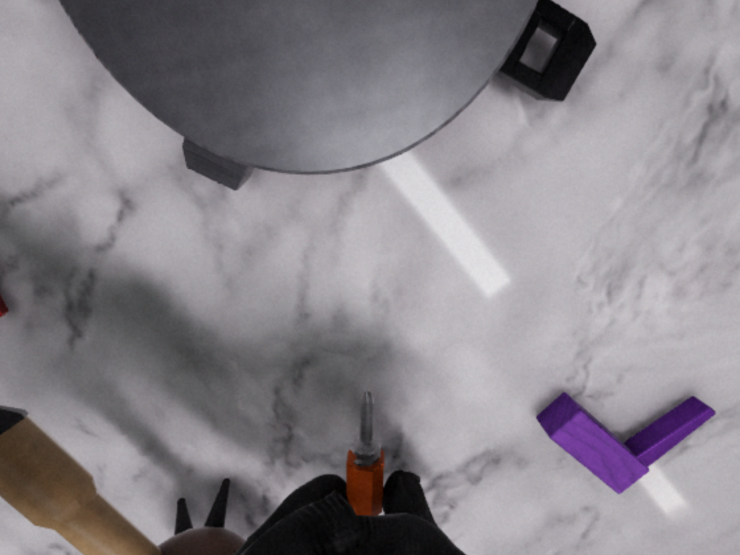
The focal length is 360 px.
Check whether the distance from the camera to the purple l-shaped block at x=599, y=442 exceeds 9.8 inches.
no
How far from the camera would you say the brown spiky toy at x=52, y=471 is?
roughly 5.0 inches
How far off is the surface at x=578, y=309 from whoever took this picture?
roughly 5.7 inches
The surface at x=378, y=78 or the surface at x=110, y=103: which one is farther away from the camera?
the surface at x=110, y=103
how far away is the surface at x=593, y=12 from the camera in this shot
roughly 4.5 inches
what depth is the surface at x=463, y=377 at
roughly 6.2 inches
